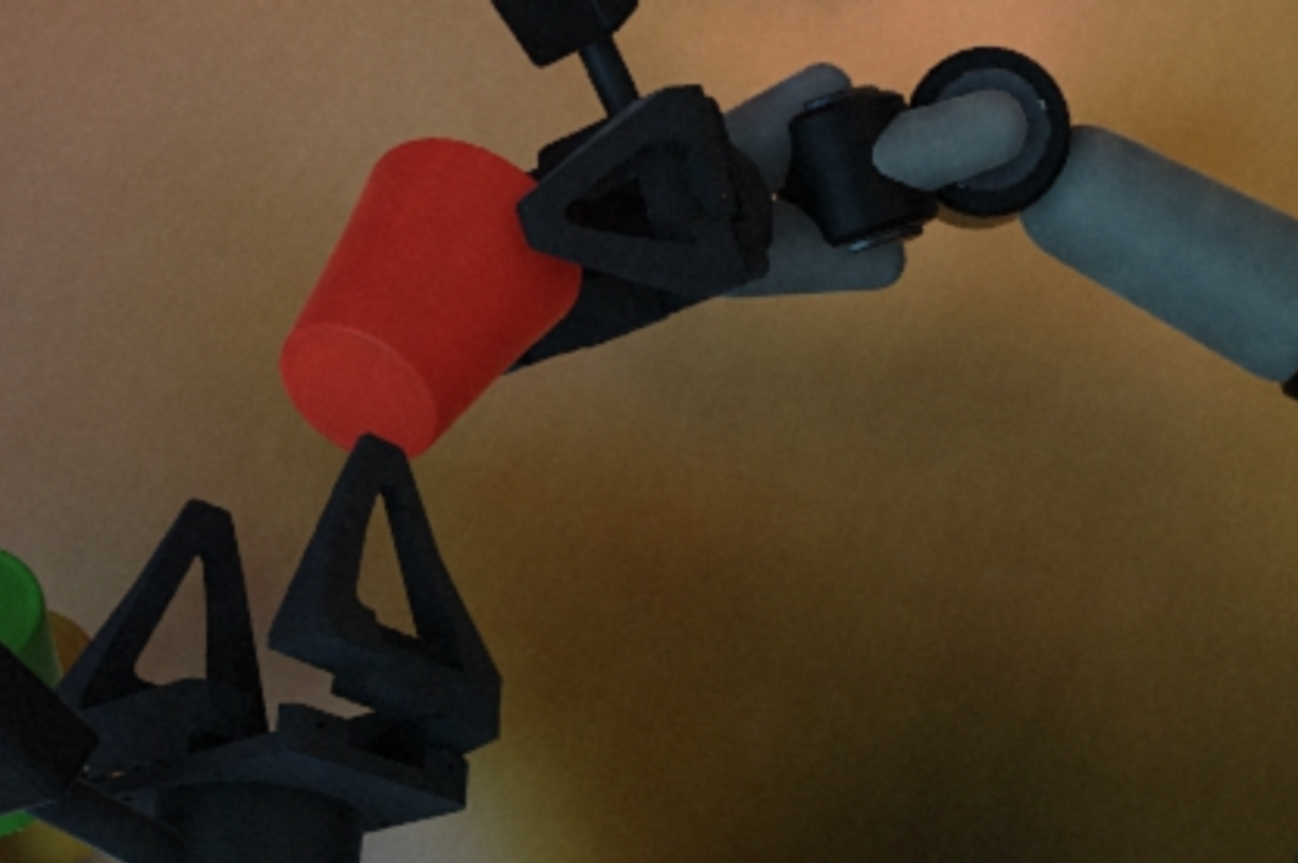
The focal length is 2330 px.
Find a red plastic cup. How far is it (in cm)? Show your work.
Location: (417, 270)
Edges: (297, 412), (531, 178)
Apparent size = sqrt((531 - 297)^2 + (412 - 178)^2) = 331 px
Actual size: about 10.3 cm
Depth = focal length * actual size / apparent size = 2330 * 10.3 / 331 = 72.5 cm
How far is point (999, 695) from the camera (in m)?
1.05
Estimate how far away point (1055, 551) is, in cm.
111.2
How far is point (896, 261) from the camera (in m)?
0.88
